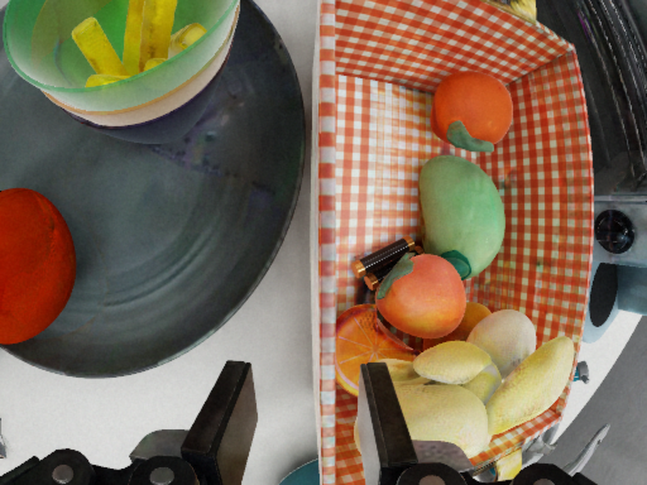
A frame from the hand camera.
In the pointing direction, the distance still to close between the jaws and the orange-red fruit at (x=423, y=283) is 87 millimetres.
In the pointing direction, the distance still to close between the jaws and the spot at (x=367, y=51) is 121 millimetres.
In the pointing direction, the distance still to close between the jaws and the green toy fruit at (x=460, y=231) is 106 millimetres.
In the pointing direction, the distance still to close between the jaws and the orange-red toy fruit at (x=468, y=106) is 103 millimetres.
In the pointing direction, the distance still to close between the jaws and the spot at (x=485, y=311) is 113 millimetres.
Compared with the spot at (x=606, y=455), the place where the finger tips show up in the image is higher.
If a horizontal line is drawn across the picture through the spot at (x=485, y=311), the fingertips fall below it.
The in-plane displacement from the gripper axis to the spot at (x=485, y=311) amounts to 114 millimetres to the right and 28 millimetres down.
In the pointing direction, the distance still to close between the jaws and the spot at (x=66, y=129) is 86 millimetres.
